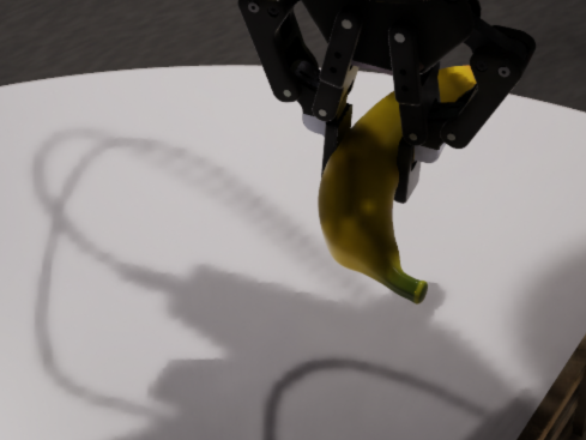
- point (159,410) depth from viewpoint: 852 mm
- more remote of the yellow banana at pixel (368,243) and point (463,253): point (463,253)
- point (29,313) camera depth: 905 mm
- point (22,423) ↔ the yellow banana at pixel (368,243) distance: 221 mm
